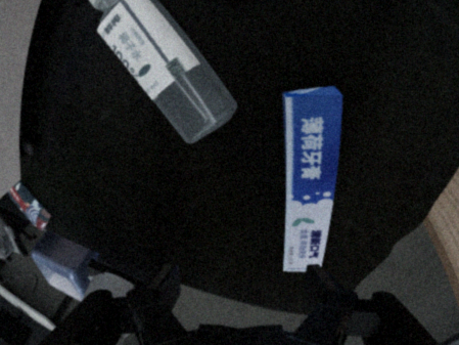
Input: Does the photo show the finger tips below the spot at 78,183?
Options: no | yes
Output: yes
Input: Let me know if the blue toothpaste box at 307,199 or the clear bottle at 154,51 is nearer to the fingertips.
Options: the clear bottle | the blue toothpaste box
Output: the blue toothpaste box
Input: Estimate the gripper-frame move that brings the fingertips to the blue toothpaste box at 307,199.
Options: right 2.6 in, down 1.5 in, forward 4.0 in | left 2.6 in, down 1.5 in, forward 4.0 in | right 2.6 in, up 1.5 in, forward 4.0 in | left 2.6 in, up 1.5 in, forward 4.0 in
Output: right 2.6 in, up 1.5 in, forward 4.0 in
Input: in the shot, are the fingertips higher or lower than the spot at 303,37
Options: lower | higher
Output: lower
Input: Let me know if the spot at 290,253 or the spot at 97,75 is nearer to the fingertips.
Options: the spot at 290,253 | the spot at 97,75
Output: the spot at 290,253
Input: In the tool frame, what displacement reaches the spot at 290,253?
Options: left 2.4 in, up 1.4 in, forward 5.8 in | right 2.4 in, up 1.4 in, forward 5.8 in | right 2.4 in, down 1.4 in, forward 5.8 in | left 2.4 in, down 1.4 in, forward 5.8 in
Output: right 2.4 in, down 1.4 in, forward 5.8 in
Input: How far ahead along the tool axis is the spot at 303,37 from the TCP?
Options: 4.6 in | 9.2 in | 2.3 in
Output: 2.3 in
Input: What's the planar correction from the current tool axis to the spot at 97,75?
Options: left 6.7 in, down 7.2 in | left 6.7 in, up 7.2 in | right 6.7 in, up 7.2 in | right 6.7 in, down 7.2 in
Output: left 6.7 in, up 7.2 in
